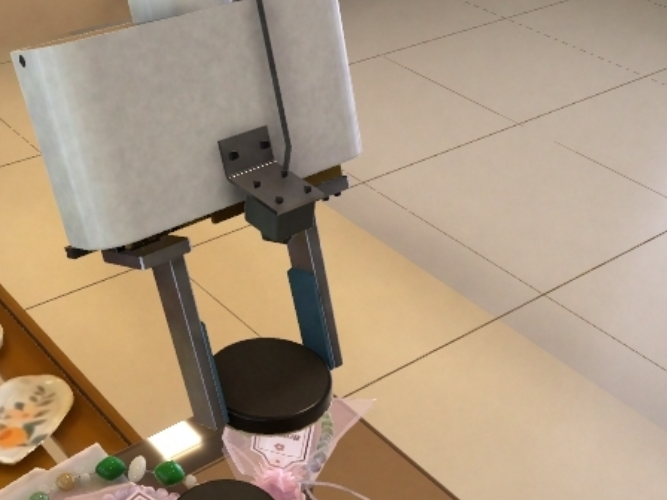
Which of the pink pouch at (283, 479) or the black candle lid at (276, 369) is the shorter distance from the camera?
black candle lid
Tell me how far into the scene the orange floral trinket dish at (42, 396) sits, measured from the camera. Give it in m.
1.24
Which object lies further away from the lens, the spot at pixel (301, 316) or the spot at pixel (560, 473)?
spot at pixel (560, 473)
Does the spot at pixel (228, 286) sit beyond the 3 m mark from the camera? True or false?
False
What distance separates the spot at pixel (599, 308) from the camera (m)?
2.37
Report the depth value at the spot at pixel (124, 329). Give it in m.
2.21
